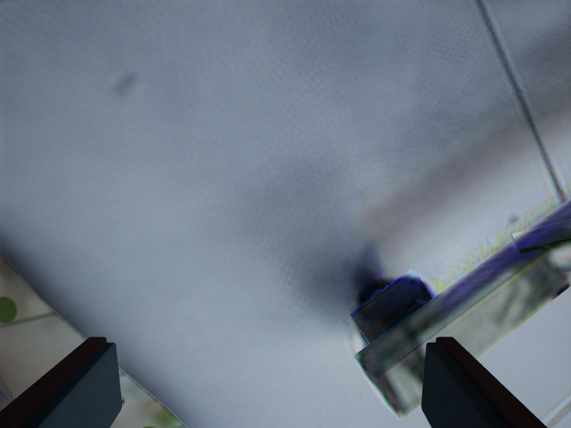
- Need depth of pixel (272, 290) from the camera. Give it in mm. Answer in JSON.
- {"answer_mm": 191}
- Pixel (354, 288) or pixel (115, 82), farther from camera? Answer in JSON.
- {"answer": "pixel (354, 288)"}
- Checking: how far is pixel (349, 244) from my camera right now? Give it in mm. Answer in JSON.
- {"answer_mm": 202}
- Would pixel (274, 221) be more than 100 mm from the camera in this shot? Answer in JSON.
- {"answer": true}
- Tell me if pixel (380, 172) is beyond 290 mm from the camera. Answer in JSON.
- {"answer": false}
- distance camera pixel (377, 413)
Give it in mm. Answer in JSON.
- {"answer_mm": 210}
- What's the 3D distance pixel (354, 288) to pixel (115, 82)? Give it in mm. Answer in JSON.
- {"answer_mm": 176}
